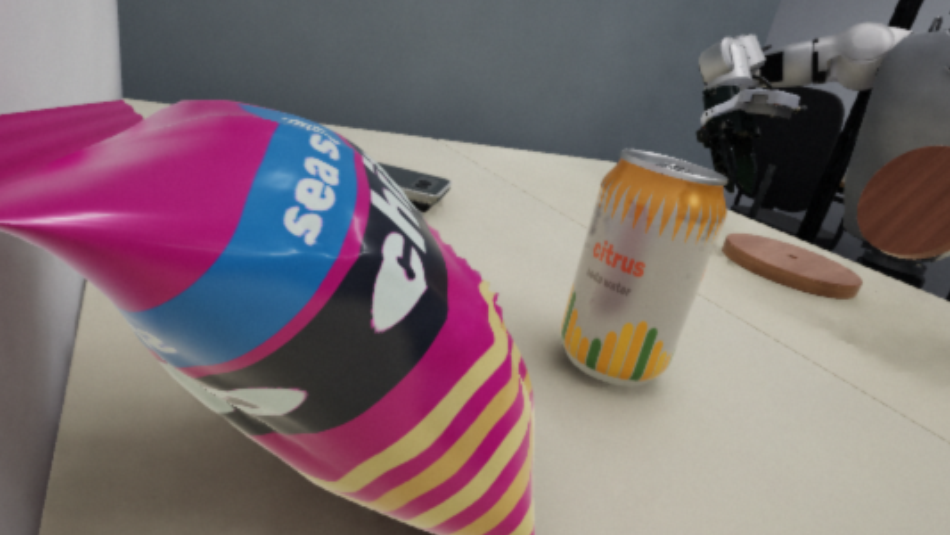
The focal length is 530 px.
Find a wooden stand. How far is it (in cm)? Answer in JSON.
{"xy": [938, 182], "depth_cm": 39.3}
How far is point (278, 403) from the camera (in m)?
0.113
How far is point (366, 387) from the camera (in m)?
0.118
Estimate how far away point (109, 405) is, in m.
0.189
